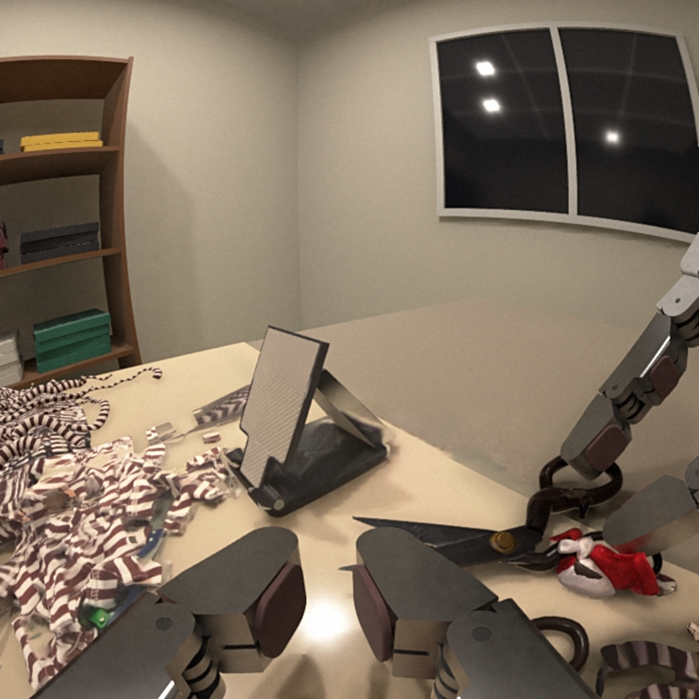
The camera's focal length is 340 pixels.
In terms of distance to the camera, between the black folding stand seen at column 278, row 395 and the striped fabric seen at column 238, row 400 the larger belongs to the striped fabric.
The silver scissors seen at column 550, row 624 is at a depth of 10.7 centimeters.
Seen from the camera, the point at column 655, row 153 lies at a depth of 92.6 centimeters.
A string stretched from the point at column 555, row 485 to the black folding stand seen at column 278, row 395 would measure 21.9 centimeters.
